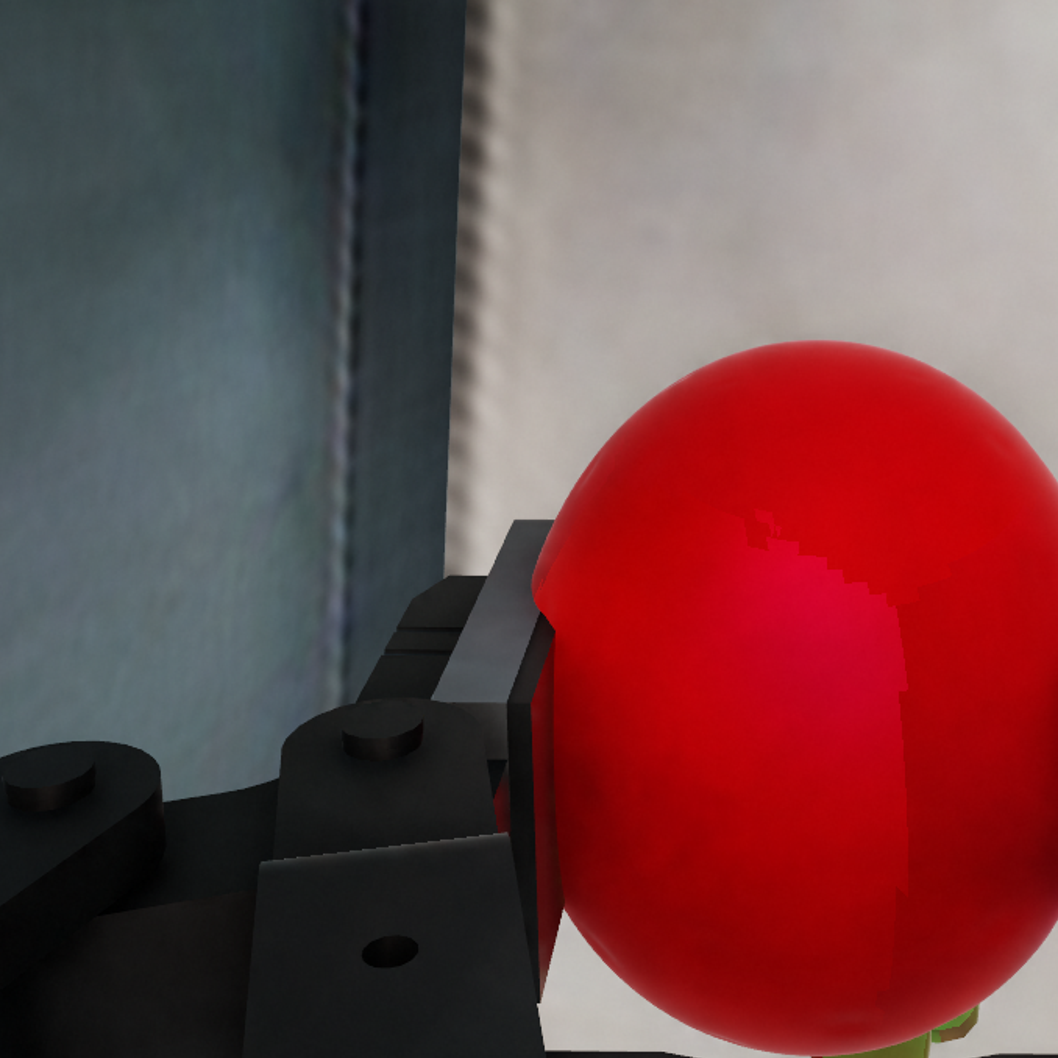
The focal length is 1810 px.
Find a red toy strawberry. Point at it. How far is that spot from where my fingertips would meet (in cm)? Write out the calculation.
Where the fingertips would meet: pixel (815, 654), depth ≈ 15.0 cm
Red toy strawberry: pixel (821, 523), depth ≈ 12.0 cm
Forward = object depth − fingertip depth = 12.0 − 15.0 = -3.0 cm
Right of the fingertips ≈ 0.0 cm
Down from the fingertips ≈ -1.5 cm
Distance = √(forward² + right² + down²) = √((-3.0)² + 0.0² + (-1.5)²) = 3.4 cm
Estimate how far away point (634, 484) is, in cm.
12.7
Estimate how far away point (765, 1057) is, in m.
0.21
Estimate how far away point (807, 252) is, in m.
0.19
